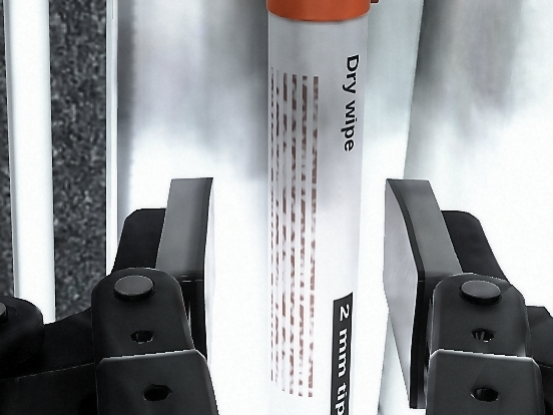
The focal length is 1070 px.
i need the depth for the white marker at (307,354) -> The white marker at (307,354) sits about 0.213 meters away.
Depth reading at pixel (256,123)? -> Around 0.208 meters.
In this picture, how far from the camera is pixel (224,188)? -> I'd estimate 0.211 meters.
